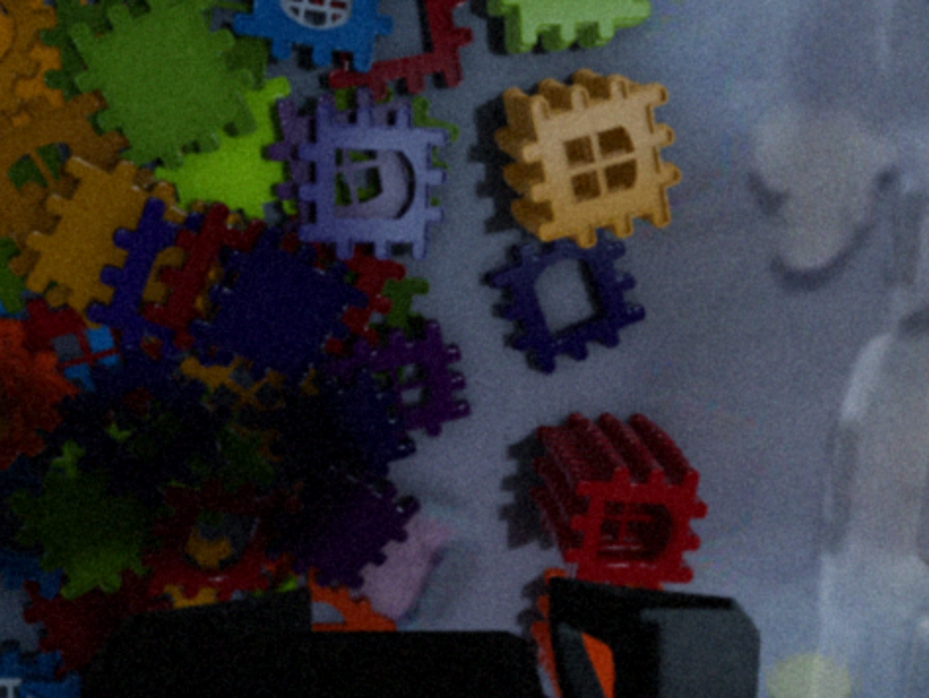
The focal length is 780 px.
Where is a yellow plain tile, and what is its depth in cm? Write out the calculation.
Position in the image: (61, 254)
Edges: (72, 306), (136, 184)
Apparent span = sqrt((136 - 72)**2 + (306 - 184)**2) = 138 px
True span ~ 4.8 cm
Distance from the camera = focal length * true span / apparent span = 780 * 4.8 / 138 = 27.1 cm
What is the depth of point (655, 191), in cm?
28.1
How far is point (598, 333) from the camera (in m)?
0.317
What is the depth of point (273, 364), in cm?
29.4
